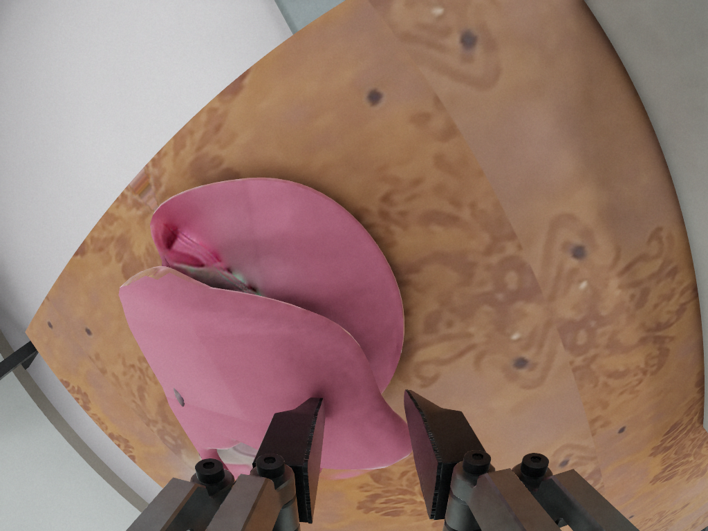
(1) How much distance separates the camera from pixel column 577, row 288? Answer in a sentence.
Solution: The camera is 172 millimeters from pixel column 577, row 288.
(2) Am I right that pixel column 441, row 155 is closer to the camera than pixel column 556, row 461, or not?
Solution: yes
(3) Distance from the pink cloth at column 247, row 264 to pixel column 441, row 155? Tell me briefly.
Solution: Looks like 104 millimeters.
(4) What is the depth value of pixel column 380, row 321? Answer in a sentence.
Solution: That's 175 millimeters.
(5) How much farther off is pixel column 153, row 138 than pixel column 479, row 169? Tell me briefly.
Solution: 750 millimeters farther.
